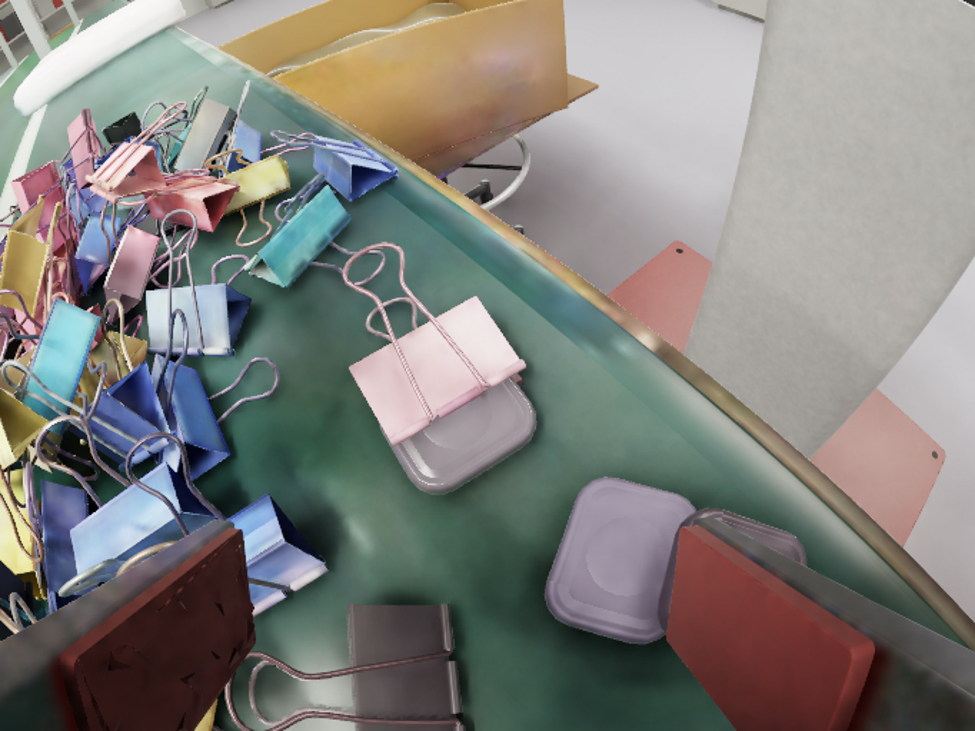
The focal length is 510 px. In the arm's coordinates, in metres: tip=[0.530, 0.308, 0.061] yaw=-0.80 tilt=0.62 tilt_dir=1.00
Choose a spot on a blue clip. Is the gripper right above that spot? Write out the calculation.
Blue clip: at (87, 255)
Going straight down, the gripper lands at: (503, 632)
Error right in the picture: about -0.241 m
Error up in the picture: about 0.184 m
Picture right, in the arm's axes = (cos(yaw), sin(yaw)) = (cos(-0.80), sin(-0.80)) = (0.697, -0.717)
Picture up, in the arm's axes = (-sin(yaw), cos(yaw)) = (0.717, 0.697)
Move = error right * picture right + error up * picture up = -0.241 * (0.697, -0.717) + 0.184 * (0.717, 0.697) = (-0.036, 0.301) m
Target = tip + move = (0.530, 0.308) + (-0.036, 0.301) = (0.494, 0.609) m
Length of the move = sqrt((-0.036)^2 + 0.301^2) = 0.303 m
Lined up (within 0.02 m)? 0.303 >= 0.02, so no
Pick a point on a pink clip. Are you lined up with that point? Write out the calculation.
Pink clip: at (133, 242)
Going straight down, the gripper lands at: (503, 632)
Error right in the picture: about -0.200 m
Error up in the picture: about 0.184 m
Picture right, in the arm's axes = (cos(yaw), sin(yaw)) = (cos(-0.80), sin(-0.80)) = (0.697, -0.717)
Picture up, in the arm's axes = (-sin(yaw), cos(yaw)) = (0.717, 0.697)
Move = error right * picture right + error up * picture up = -0.200 * (0.697, -0.717) + 0.184 * (0.717, 0.697) = (-0.007, 0.272) m
Target = tip + move = (0.530, 0.308) + (-0.007, 0.272) = (0.523, 0.580) m
Length of the move = sqrt((-0.007)^2 + 0.272^2) = 0.272 m
Lined up (within 0.02 m)? 0.272 >= 0.02, so no
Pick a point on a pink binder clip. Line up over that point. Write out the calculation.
Pink binder clip: at (419, 371)
Going straight down, the gripper lands at: (503, 632)
Error right in the picture: about -0.023 m
Error up in the picture: about 0.084 m
Picture right, in the arm's axes = (cos(yaw), sin(yaw)) = (cos(-0.80), sin(-0.80)) = (0.697, -0.717)
Picture up, in the arm's axes = (-sin(yaw), cos(yaw)) = (0.717, 0.697)
Move = error right * picture right + error up * picture up = -0.023 * (0.697, -0.717) + 0.084 * (0.717, 0.697) = (0.044, 0.075) m
Target = tip + move = (0.530, 0.308) + (0.044, 0.075) = (0.574, 0.383) m
Length of the move = sqrt(0.044^2 + 0.075^2) = 0.087 m
Lined up before the move (within 0.02 m)? 0.087 >= 0.02, so no
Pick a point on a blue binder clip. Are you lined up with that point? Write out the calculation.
Blue binder clip: at (263, 528)
Going straight down, the gripper lands at: (503, 632)
Error right in the picture: about -0.067 m
Error up in the picture: about 0.026 m
Picture right, in the arm's axes = (cos(yaw), sin(yaw)) = (cos(-0.80), sin(-0.80)) = (0.697, -0.717)
Picture up, in the arm's axes = (-sin(yaw), cos(yaw)) = (0.717, 0.697)
Move = error right * picture right + error up * picture up = -0.067 * (0.697, -0.717) + 0.026 * (0.717, 0.697) = (-0.028, 0.066) m
Target = tip + move = (0.530, 0.308) + (-0.028, 0.066) = (0.502, 0.374) m
Length of the move = sqrt((-0.028)^2 + 0.066^2) = 0.072 m
Lined up (within 0.02 m)? 0.072 >= 0.02, so no
